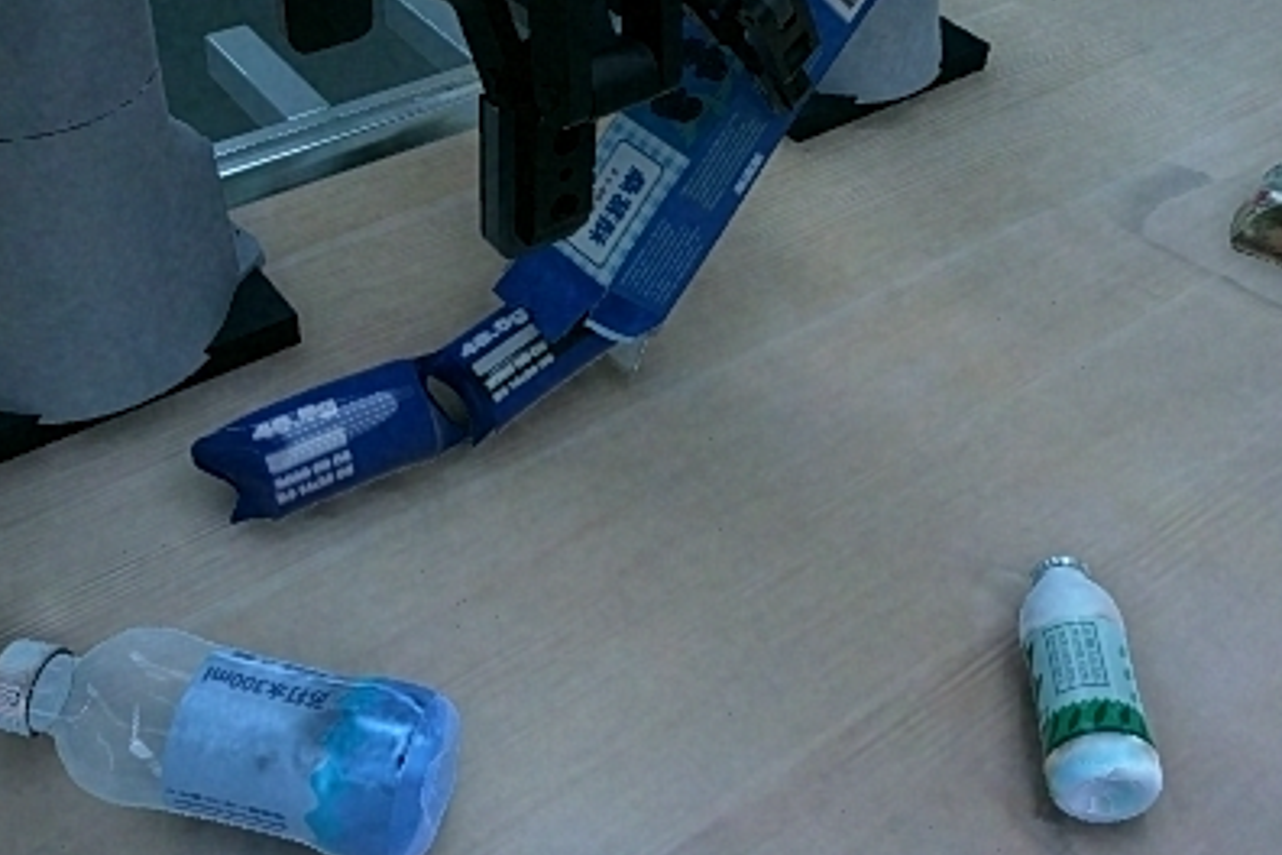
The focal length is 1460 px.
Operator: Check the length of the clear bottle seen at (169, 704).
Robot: 5.9 inches.
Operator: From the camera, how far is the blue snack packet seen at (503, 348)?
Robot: 26.1 inches.
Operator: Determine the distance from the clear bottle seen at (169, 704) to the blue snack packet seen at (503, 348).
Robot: 8.7 inches.
